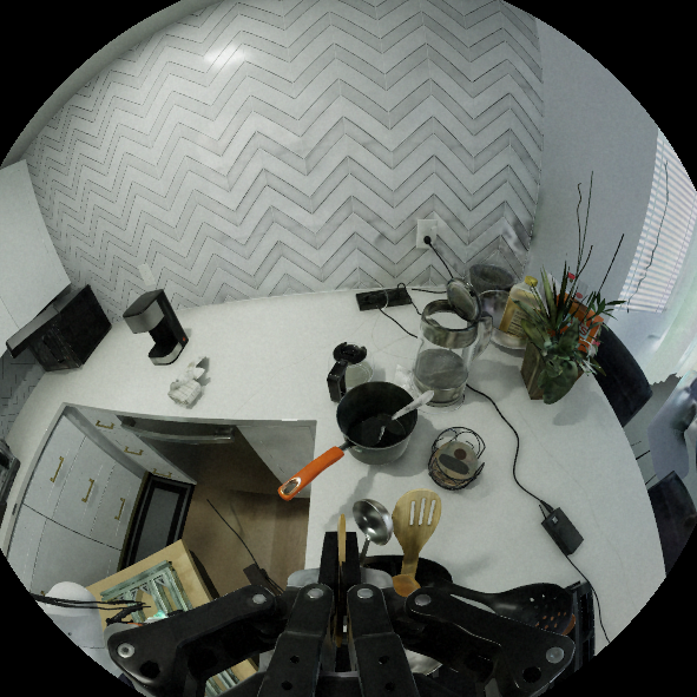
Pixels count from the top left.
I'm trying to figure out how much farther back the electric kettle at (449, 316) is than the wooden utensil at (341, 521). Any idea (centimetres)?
Subtracting the depth of the wooden utensil at (341, 521) from that of the electric kettle at (449, 316) gives 54.5 cm.
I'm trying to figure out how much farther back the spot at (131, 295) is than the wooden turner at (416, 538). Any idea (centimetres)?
Subtracting the depth of the wooden turner at (416, 538) from that of the spot at (131, 295) gives 84.0 cm.
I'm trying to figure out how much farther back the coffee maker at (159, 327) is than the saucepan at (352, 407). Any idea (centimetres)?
Subtracting the depth of the saucepan at (352, 407) from that of the coffee maker at (159, 327) gives 30.0 cm.
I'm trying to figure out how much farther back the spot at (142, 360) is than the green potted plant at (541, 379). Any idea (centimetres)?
Subtracting the depth of the green potted plant at (541, 379) from that of the spot at (142, 360) gives 39.5 cm.
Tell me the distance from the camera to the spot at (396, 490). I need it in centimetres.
The z-distance from the camera to the spot at (396, 490) is 51.5 cm.
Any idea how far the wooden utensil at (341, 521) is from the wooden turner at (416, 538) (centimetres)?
A string stretched from the wooden utensil at (341, 521) to the wooden turner at (416, 538) would measure 26.9 cm.
